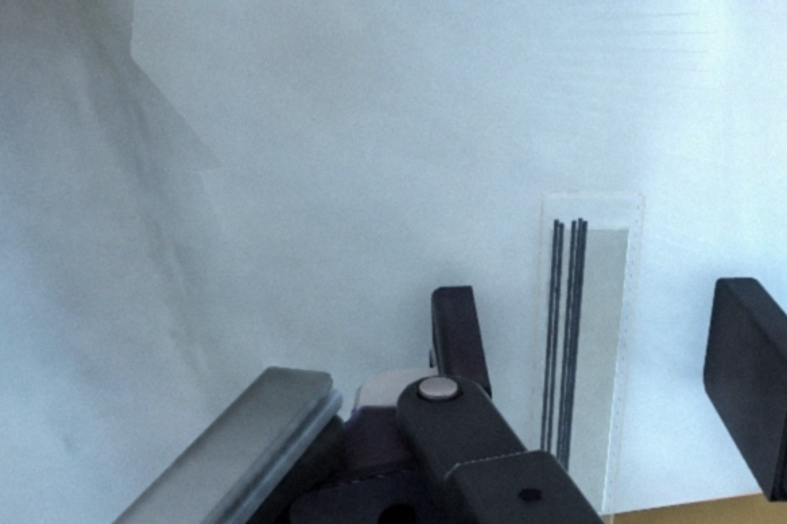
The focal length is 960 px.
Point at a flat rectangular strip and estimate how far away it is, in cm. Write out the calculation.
Position in the image: (585, 383)
Edge pixels: (533, 351), (629, 361)
Apparent span = √((629 − 533)² + (361 − 351)²) = 97 px
Real span ≈ 1.7 cm
Distance = focal length × real span / apparent span = 960 × 1.7 / 97 = 16.8 cm
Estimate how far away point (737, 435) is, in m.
0.15
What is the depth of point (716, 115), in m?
0.15
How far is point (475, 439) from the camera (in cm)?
11.2
